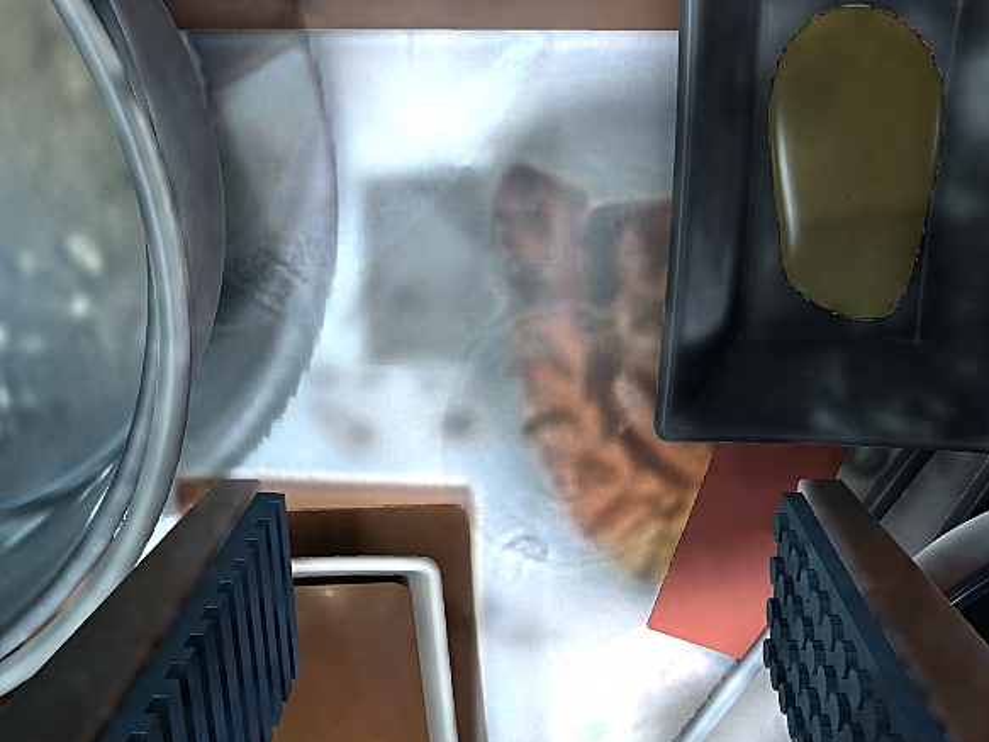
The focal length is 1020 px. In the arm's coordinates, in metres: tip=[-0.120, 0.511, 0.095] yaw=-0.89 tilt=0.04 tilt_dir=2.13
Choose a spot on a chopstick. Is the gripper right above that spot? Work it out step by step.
Chopstick: pixel (731, 691)
Where the gripper would land: (556, 332)
Gap right in the picture: about 0.040 m
Gap up in the picture: about -0.080 m
Picture right, in the arm's axes = (cos(yaw), sin(yaw)) = (cos(-0.89), sin(-0.89)) = (0.629, -0.777)
Picture up, in the arm's axes = (-sin(yaw), cos(yaw)) = (0.777, 0.629)
Move = gap right * picture right + gap up * picture up = 0.040 * (0.629, -0.777) + (-0.080) * (0.777, 0.629) = (-0.037, -0.081) m
New position = tip + move = (-0.120, 0.511) + (-0.037, -0.081) = (-0.157, 0.430) m
Distance to move = sqrt((-0.037)^2 + (-0.081)^2) = 0.089 m
Lined up (within 0.02 m)? 0.089 >= 0.02, so no
